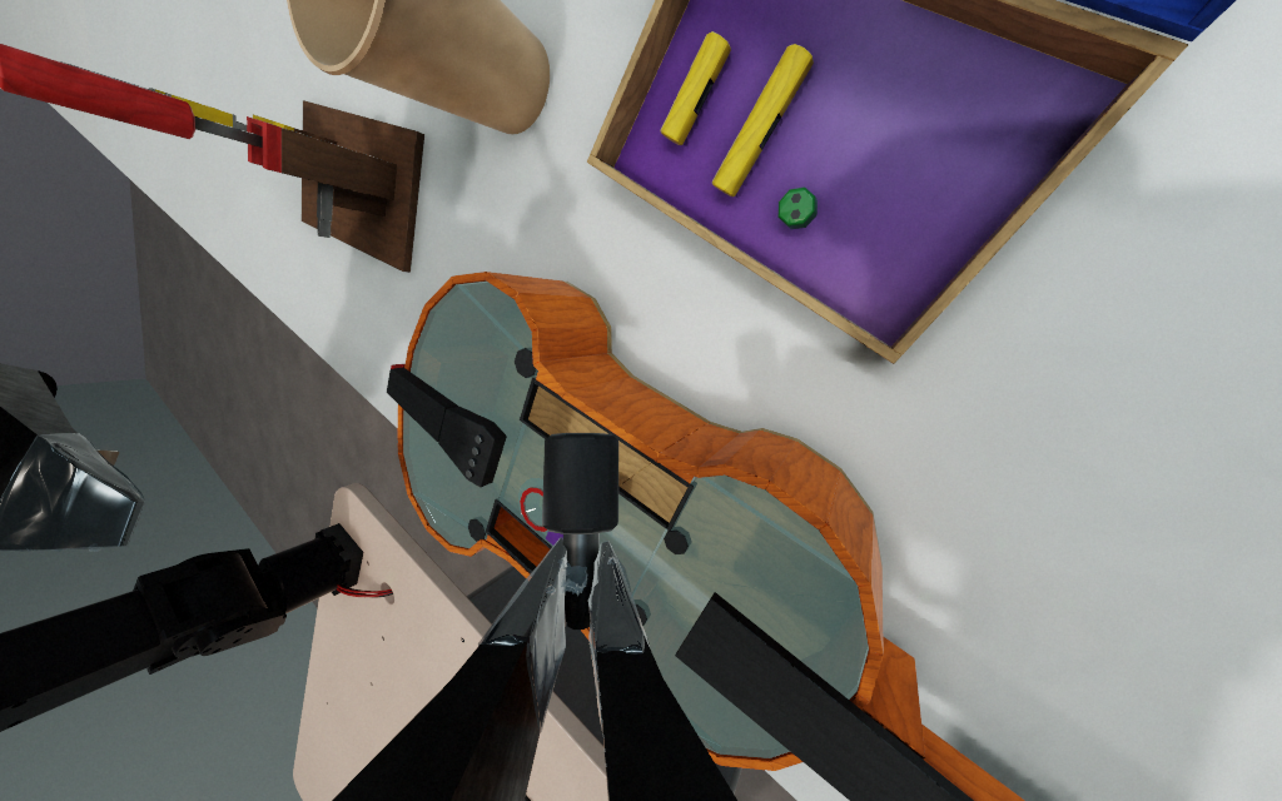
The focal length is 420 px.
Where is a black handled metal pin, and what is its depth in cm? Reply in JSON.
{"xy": [570, 484], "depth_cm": 9.0}
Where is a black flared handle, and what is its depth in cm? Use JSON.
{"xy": [478, 439], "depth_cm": 19.7}
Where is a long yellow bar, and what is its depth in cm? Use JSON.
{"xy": [749, 139], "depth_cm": 16.8}
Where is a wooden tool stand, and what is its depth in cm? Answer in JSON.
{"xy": [367, 162], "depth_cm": 27.7}
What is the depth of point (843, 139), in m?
0.162
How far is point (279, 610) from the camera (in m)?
0.400
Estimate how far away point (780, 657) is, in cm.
14.4
